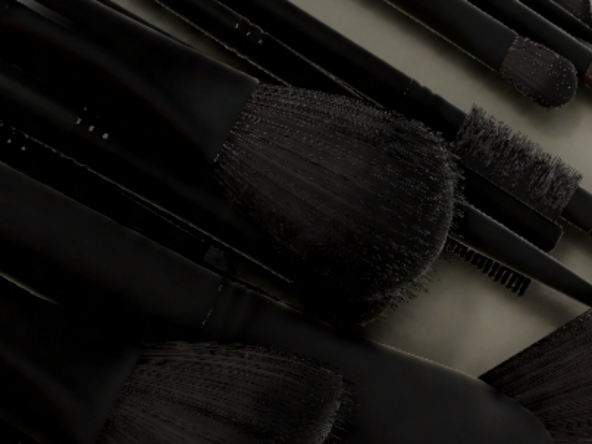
- distance camera to the point at (444, 38): 0.28 m
- nearer item, the point at (157, 430) vs the point at (573, 37): the point at (157, 430)
- camera depth of the point at (466, 36): 0.27 m
